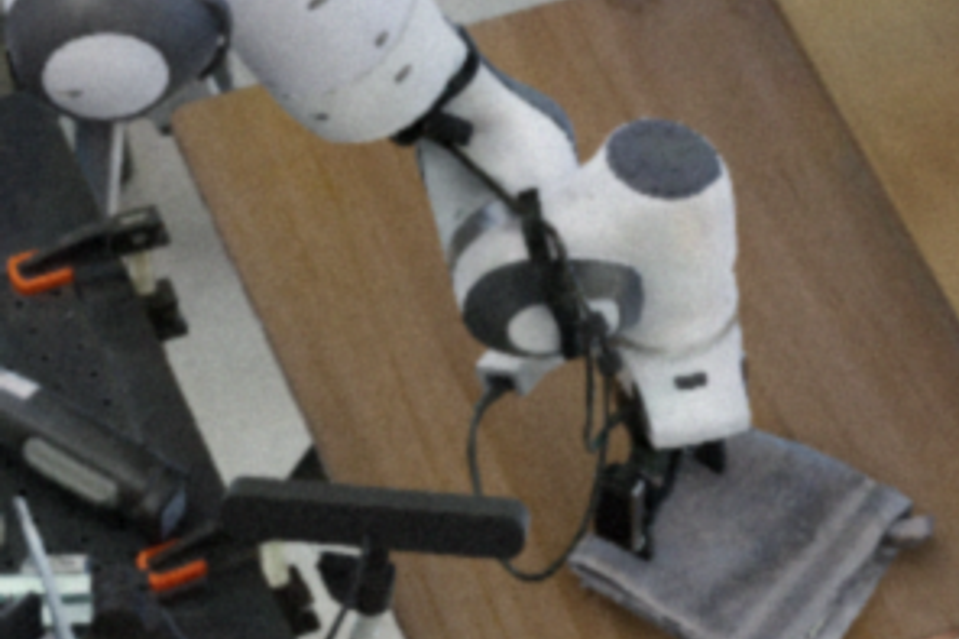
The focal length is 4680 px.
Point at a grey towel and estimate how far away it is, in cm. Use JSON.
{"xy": [772, 517], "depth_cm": 312.1}
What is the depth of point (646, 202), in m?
2.84
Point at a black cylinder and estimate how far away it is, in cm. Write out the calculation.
Position in the image: (76, 455)
Endpoints: (61, 485), (104, 422)
Apparent size = √((104 - 61)² + (485 - 422)²) = 76 px
True size ≈ 4.9 cm
Depth = focal length × true size / apparent size = 4680 × 4.9 / 76 = 301.7 cm
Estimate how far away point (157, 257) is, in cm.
419.1
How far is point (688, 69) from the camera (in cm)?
338.5
